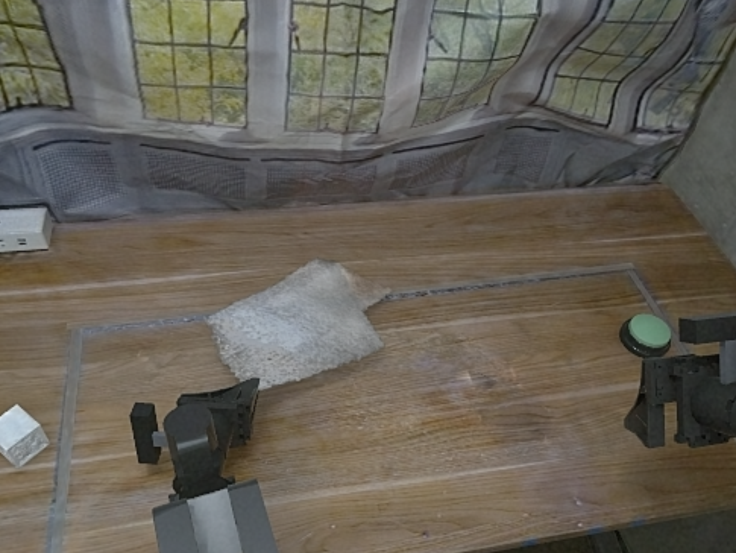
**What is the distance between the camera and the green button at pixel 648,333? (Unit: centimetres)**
around 112.7 cm

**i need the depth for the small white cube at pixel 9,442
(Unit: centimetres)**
around 86.1 cm

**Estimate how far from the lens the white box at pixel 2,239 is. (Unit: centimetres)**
around 114.6 cm

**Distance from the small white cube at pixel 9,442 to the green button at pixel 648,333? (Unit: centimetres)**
around 101.4 cm

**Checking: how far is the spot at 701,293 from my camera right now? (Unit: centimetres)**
around 126.7 cm

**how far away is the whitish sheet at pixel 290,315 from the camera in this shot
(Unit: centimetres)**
around 105.7 cm

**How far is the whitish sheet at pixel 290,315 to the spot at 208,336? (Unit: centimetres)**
around 14.9 cm

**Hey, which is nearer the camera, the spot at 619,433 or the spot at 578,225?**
the spot at 619,433

